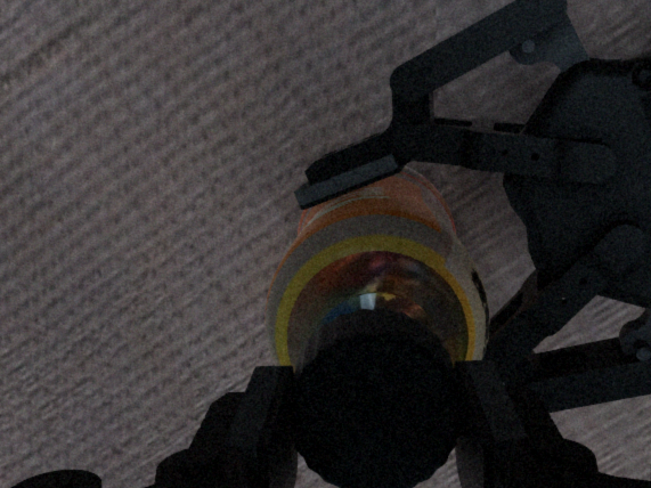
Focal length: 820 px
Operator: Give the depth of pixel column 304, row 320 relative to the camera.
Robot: 20.6 cm.
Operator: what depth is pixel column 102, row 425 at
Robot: 40.8 cm.
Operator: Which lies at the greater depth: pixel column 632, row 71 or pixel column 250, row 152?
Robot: Pixel column 250, row 152.
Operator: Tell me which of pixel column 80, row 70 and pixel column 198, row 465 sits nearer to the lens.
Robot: Pixel column 198, row 465.
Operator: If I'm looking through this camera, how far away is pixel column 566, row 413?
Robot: 39.4 cm.
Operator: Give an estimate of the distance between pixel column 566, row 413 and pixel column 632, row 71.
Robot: 20.4 cm.
